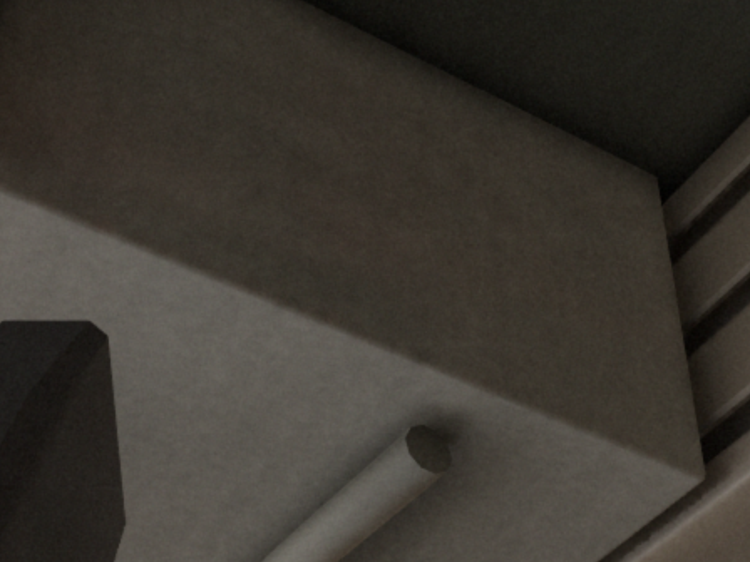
### Would moving the gripper 5cm in its pointing direction leave it still before the point at (638,358)? Answer yes or no.
Yes.

### Compute the lateral displacement of the point at (638,358) from the center of the fingertips. Use cm.
Right: 3.3cm.

